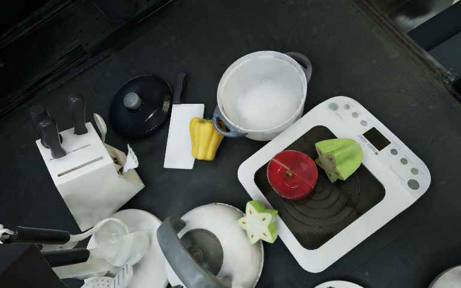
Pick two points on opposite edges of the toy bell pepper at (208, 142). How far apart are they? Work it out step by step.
Real size ≈ 6.0 cm
Edges: (207, 117), (209, 160)
Size in the image = √((209 − 207)² + (160 − 117)²) = 43 px
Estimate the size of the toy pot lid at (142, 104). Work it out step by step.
Real size ≈ 12.0 cm
Edges: (115, 133), (166, 81)
Size in the image = √((166 − 115)² + (133 − 81)²) = 73 px
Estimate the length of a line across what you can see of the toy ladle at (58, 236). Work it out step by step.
Real size ≈ 13.8 cm
Edges: (5, 241), (130, 230)
Size in the image = √((130 − 5)² + (241 − 230)²) = 125 px
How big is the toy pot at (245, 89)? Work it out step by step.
Real size ≈ 12.1 cm
Edges: (254, 139), (269, 51)
Size in the image = √((269 − 254)² + (139 − 51)²) = 89 px
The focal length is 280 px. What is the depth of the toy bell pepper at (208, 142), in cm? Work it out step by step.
Distance from the camera = focal length × real size / size in the image = 280 × 6.0 / 43 = 39.1 cm
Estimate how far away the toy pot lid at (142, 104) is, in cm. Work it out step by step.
Distance from the camera = focal length × real size / size in the image = 280 × 12.0 / 73 = 46.0 cm
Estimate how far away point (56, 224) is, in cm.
45.3
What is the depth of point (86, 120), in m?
0.503
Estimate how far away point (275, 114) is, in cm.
40.7
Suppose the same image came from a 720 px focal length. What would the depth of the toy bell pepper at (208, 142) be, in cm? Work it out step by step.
Distance from the camera = focal length × real size / size in the image = 720 × 6.0 / 43 = 100.5 cm
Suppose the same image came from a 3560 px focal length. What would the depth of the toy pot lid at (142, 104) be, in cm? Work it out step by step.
Distance from the camera = focal length × real size / size in the image = 3560 × 12.0 / 73 = 585.2 cm
